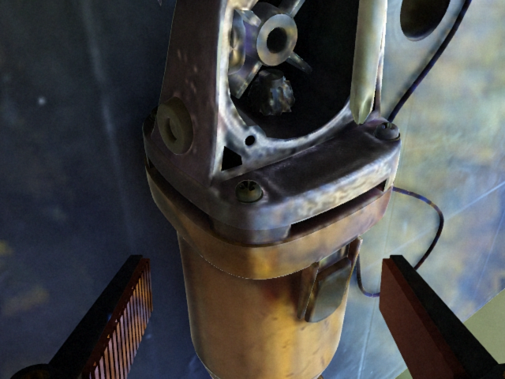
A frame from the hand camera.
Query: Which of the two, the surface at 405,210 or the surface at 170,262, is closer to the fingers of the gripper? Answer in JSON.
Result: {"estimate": "surface at 170,262"}
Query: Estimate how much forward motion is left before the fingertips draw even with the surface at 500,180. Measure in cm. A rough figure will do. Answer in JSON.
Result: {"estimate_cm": 23}
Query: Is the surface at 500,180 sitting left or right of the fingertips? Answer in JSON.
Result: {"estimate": "right"}
